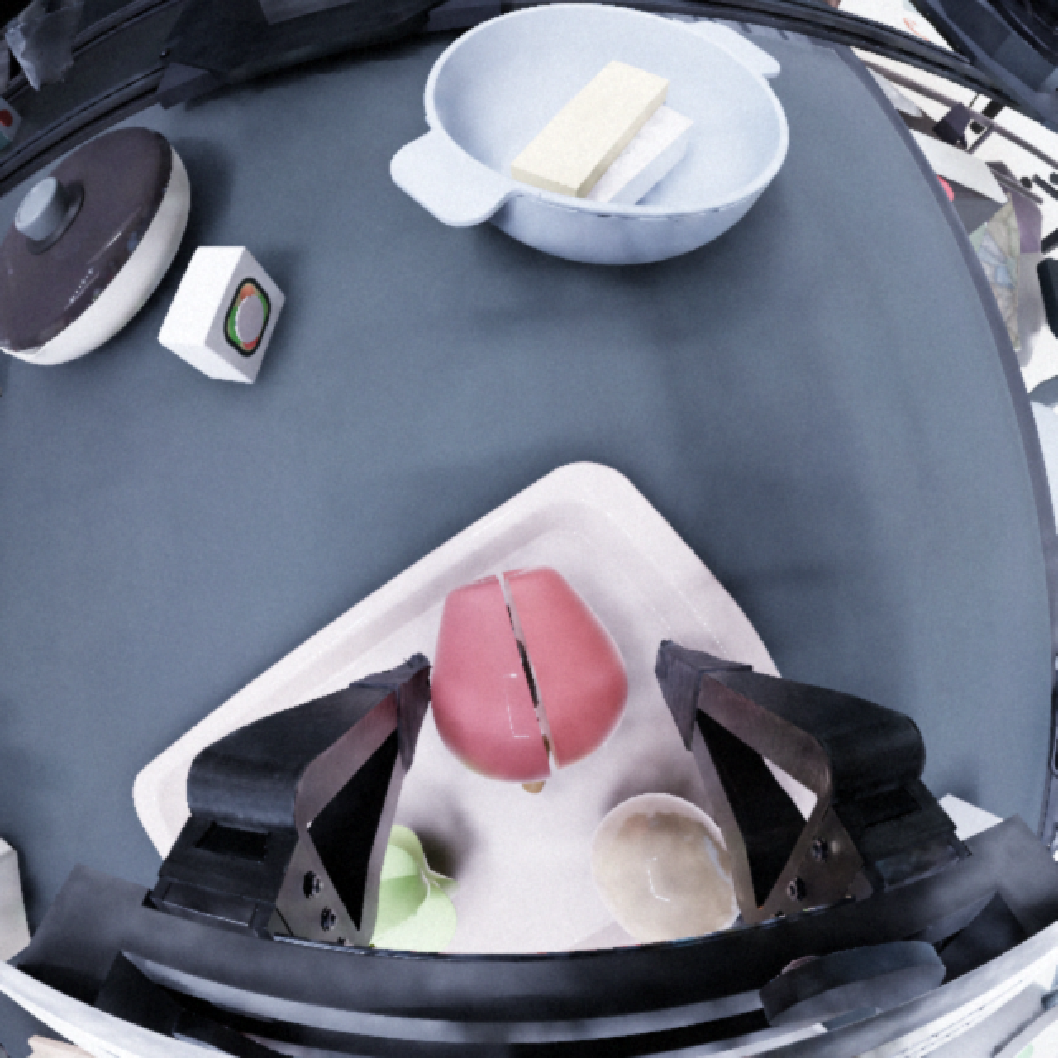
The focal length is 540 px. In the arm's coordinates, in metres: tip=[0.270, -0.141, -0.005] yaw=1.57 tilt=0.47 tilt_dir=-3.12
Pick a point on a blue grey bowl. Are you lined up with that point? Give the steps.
Blue grey bowl: pixel (473, 142)
Spot straight below the gripper: (544, 656)
Offset right in the image ≈ -0.025 m
Offset up in the image ≈ 0.183 m
Image right, in the arm's axes = (cos(yaw), sin(yaw)) = (cos(1.57), sin(1.57)) = (0.001, 1.000)
Image up, in the arm's axes = (-sin(yaw), cos(yaw)) = (-1.000, 0.001)
Move = offset right · image right + offset up · image up = -0.025 · (0.001, 1.000) + 0.183 · (-1.000, 0.001) = (-0.183, -0.025) m
New position = tip + move = (0.270, -0.141) + (-0.183, -0.025) = (0.087, -0.166) m
Length of the move = √((-0.183)² + (-0.025)²) = 0.185 m
Lined up (within 0.02 m)? 0.185 ≥ 0.02, so no
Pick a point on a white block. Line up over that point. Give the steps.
White block: pixel (243, 313)
Spot straight below the gripper: (544, 656)
Offset right in the image ≈ -0.099 m
Offset up in the image ≈ 0.109 m
Image right, in the arm's axes = (cos(yaw), sin(yaw)) = (cos(1.57), sin(1.57)) = (0.001, 1.000)
Image up, in the arm's axes = (-sin(yaw), cos(yaw)) = (-1.000, 0.001)
Move = offset right · image right + offset up · image up = -0.099 · (0.001, 1.000) + 0.109 · (-1.000, 0.001) = (-0.109, -0.099) m
New position = tip + move = (0.270, -0.141) + (-0.109, -0.099) = (0.161, -0.240) m
Length of the move = √((-0.109)² + (-0.099)²) = 0.147 m
Lined up to begin with (within 0.02 m)? 0.147 ≥ 0.02, so no
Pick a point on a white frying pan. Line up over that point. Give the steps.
White frying pan: pixel (73, 346)
Spot straight below the gripper: (544, 656)
Offset right in the image ≈ -0.185 m
Offset up in the image ≈ 0.110 m
Image right, in the arm's axes = (cos(yaw), sin(yaw)) = (cos(1.57), sin(1.57)) = (0.001, 1.000)
Image up, in the arm's axes = (-sin(yaw), cos(yaw)) = (-1.000, 0.001)
Move = offset right · image right + offset up · image up = -0.185 · (0.001, 1.000) + 0.110 · (-1.000, 0.001) = (-0.110, -0.185) m
New position = tip + move = (0.270, -0.141) + (-0.110, -0.185) = (0.160, -0.326) m
Length of the move = √((-0.110)² + (-0.185)²) = 0.215 m
Lined up to begin with (within 0.02 m)? 0.215 ≥ 0.02, so no
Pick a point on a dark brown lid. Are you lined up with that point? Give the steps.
Dark brown lid: pixel (50, 238)
Spot straight below the gripper: (544, 656)
Offset right in the image ≈ -0.195 m
Offset up in the image ≈ 0.151 m
Image right, in the arm's axes = (cos(yaw), sin(yaw)) = (cos(1.57), sin(1.57)) = (0.001, 1.000)
Image up, in the arm's axes = (-sin(yaw), cos(yaw)) = (-1.000, 0.001)
Move = offset right · image right + offset up · image up = -0.195 · (0.001, 1.000) + 0.151 · (-1.000, 0.001) = (-0.151, -0.195) m
New position = tip + move = (0.270, -0.141) + (-0.151, -0.195) = (0.119, -0.336) m
Length of the move = √((-0.151)² + (-0.195)²) = 0.247 m
Lined up (within 0.02 m)? 0.247 ≥ 0.02, so no
